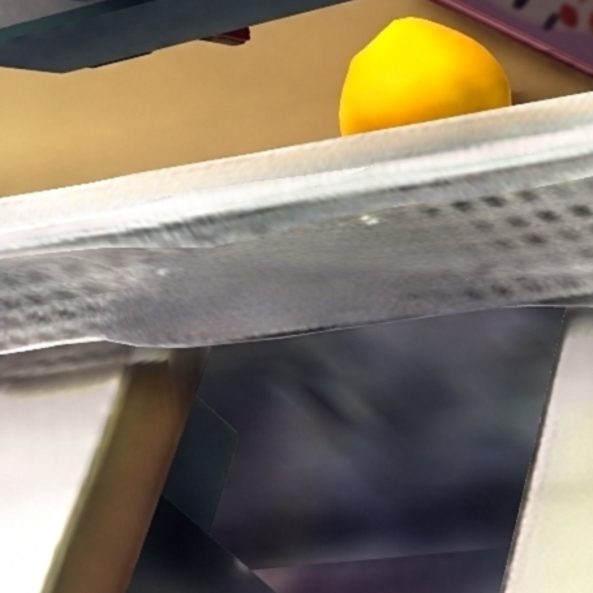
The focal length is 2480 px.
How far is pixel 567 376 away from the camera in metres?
0.960

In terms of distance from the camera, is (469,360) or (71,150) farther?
(469,360)

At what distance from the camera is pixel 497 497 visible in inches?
73.19

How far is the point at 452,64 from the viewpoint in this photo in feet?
2.861

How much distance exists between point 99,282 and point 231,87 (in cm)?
9.9

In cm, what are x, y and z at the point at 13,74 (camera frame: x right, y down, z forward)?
(-12.1, -9.5, 105.8)

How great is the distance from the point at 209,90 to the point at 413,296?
119 millimetres

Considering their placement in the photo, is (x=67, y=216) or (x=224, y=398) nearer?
(x=67, y=216)

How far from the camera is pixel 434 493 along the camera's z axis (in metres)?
1.877

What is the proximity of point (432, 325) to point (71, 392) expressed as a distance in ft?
2.078

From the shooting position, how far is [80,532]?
1029 mm

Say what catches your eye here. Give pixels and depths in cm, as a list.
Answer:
- white basket [589, 157]: 80.3 cm

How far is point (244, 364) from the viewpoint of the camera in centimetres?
177.6

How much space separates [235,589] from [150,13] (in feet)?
2.675

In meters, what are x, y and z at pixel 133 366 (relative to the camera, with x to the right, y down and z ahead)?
(-0.070, 0.030, 1.064)

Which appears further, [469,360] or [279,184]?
[469,360]

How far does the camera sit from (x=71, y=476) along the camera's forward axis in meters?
1.037

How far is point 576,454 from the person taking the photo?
3.062 ft
